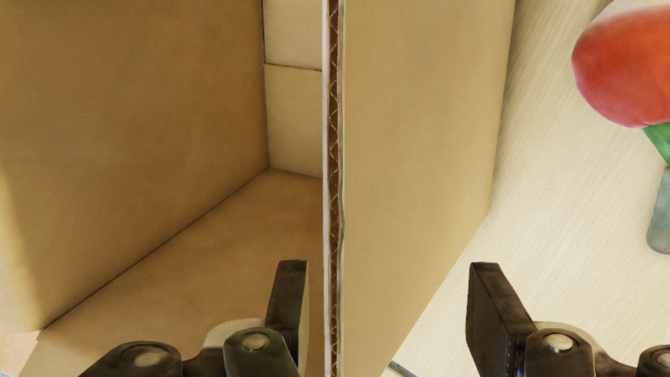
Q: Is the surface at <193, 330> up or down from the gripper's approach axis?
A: It's down.
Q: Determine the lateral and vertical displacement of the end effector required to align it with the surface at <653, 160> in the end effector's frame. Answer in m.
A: It's 0.20 meters right and 0.04 meters down in the gripper's frame.
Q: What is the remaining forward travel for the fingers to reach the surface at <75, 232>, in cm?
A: I'd say 23 centimeters.
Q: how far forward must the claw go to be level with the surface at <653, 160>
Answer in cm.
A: 28 centimeters.
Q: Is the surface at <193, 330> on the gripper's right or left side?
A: Confirmed: left.
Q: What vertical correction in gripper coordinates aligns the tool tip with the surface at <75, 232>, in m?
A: You'd move 0.07 meters down.
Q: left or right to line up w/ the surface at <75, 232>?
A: Confirmed: left.
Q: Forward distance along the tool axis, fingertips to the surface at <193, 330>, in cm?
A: Close to 20 centimeters.
